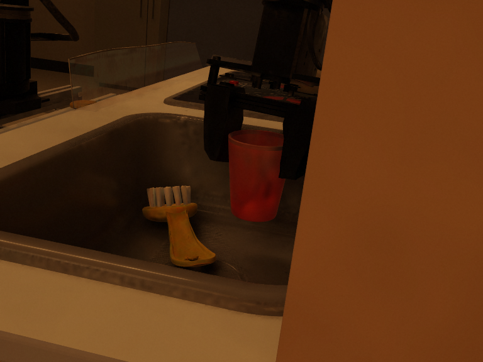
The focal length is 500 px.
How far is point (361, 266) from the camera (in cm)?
12.2
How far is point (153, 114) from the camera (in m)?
0.392
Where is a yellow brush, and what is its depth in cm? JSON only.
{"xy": [177, 231], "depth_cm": 34.7}
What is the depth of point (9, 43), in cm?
48.6
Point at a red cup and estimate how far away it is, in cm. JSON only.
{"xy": [257, 158], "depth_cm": 30.6}
